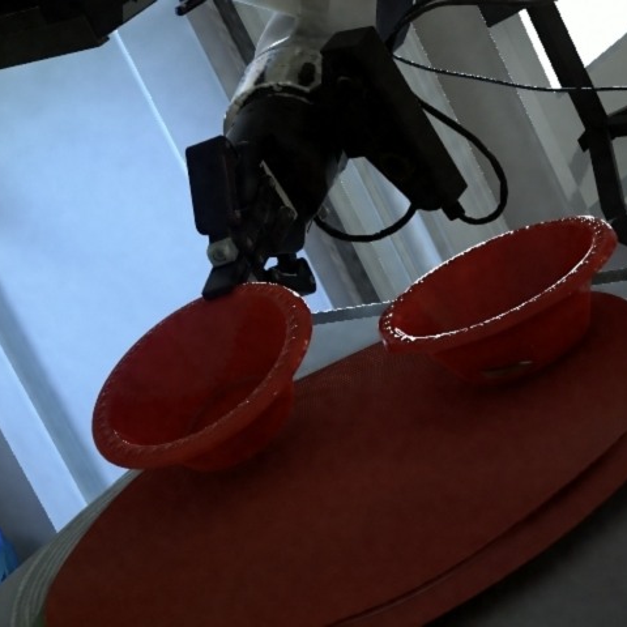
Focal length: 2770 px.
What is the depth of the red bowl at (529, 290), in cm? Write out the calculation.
Real size: about 12.2 cm
Opposite edges: (416, 352), (612, 254)
Size in the image = sqrt((612 - 416)^2 + (352 - 254)^2) = 219 px
Distance from the camera = focal length * real size / size in the image = 2770 * 12.2 / 219 = 154.3 cm
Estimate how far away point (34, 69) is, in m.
3.341
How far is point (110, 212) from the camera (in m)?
3.398
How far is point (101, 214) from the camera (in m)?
3.411
